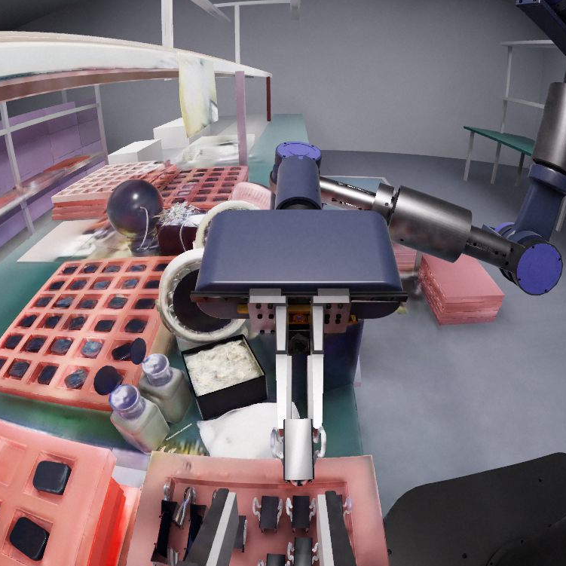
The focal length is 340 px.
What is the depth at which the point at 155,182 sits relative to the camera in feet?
3.944

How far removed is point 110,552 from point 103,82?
93.4cm

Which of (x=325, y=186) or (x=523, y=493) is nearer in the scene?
(x=325, y=186)

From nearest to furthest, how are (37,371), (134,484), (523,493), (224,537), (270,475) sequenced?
(224,537), (270,475), (134,484), (37,371), (523,493)

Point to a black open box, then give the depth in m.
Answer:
(206, 404), 0.432 m

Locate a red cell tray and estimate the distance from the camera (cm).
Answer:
[243,171], 125.4 cm

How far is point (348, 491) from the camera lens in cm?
27.2

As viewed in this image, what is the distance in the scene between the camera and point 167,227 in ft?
2.584

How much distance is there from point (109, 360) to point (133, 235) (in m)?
0.446

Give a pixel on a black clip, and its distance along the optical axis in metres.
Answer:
(295,432), 0.162 metres

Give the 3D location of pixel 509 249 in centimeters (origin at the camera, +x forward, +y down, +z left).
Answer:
(35.3, -3.9, -27.7)

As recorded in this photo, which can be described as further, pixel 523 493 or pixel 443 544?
pixel 523 493

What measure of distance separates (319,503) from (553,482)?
0.864m

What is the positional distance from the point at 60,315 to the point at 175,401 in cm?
39.1

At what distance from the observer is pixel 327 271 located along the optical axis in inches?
9.55

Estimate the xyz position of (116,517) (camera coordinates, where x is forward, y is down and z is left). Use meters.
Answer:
(0.281, 0.255, 0.182)

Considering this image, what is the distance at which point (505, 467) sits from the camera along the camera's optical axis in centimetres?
61.2

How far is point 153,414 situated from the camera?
1.268 ft

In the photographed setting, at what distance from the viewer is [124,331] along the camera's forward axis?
23.33 inches

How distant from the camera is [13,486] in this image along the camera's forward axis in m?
0.220
